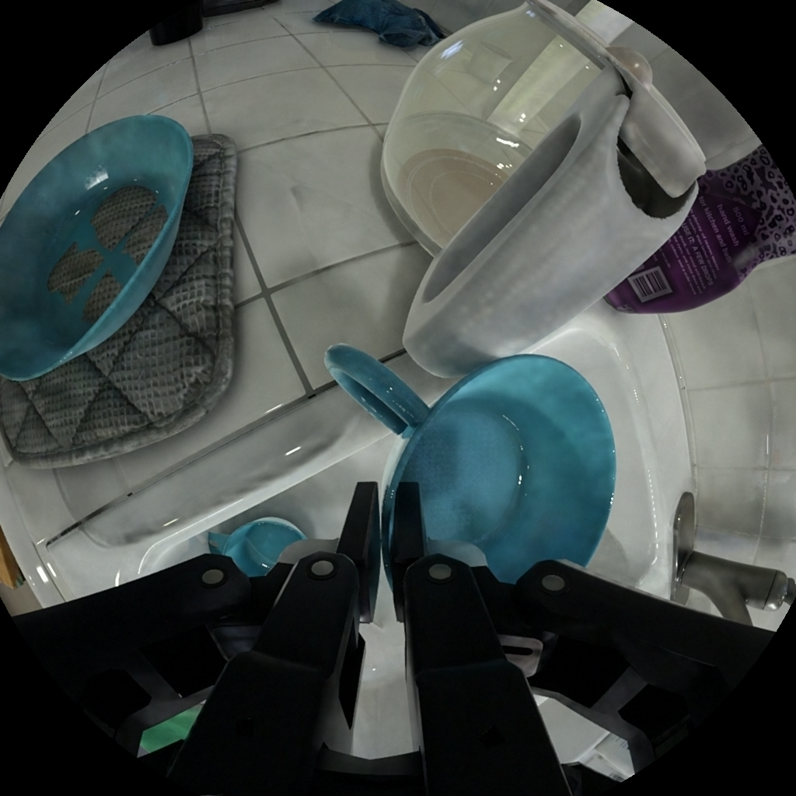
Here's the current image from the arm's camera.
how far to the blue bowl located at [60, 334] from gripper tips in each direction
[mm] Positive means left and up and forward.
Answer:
177, 68, 10
